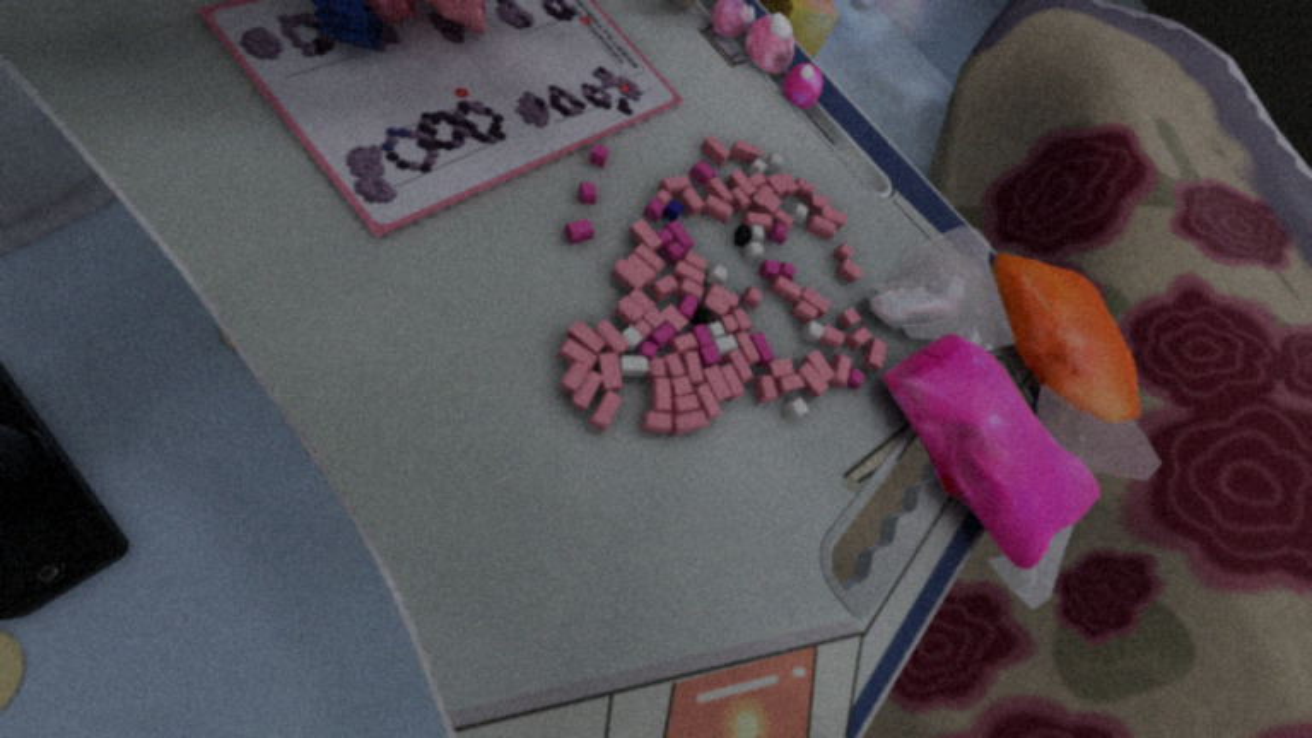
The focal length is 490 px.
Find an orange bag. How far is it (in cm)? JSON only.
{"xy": [1095, 383], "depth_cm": 29.0}
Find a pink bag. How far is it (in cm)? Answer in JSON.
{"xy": [943, 412], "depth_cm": 24.9}
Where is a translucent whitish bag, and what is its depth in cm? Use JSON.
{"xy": [964, 303], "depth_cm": 29.1}
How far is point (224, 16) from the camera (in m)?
0.227
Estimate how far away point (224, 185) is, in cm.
20.4
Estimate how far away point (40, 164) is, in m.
0.403
